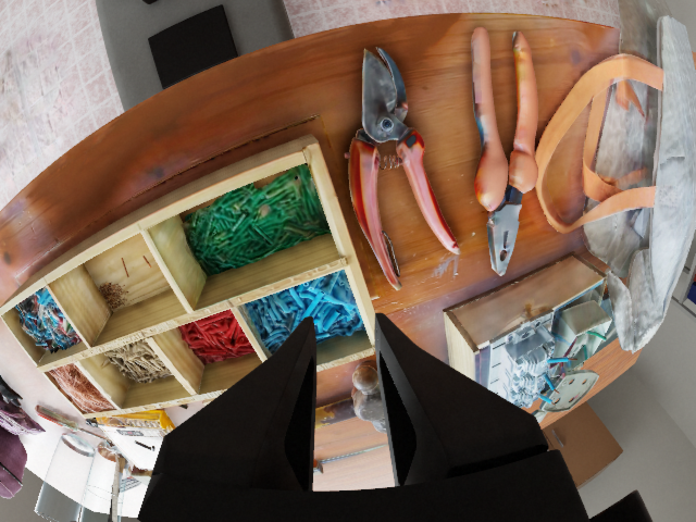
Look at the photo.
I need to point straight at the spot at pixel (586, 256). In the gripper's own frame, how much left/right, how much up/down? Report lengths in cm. 28.6 cm to the right, 5.5 cm down.
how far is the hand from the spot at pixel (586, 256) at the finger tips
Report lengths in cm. 32.8 cm.
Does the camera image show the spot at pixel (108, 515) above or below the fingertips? Below.
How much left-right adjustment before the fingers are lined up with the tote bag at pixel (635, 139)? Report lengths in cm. 32.6 cm to the right.
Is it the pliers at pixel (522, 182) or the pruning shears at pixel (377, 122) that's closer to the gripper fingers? The pruning shears.
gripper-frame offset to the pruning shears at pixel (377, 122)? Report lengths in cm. 2.4 cm to the right, 6.7 cm up, 10.7 cm forward.
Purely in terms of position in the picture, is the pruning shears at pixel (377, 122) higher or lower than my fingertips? Higher.
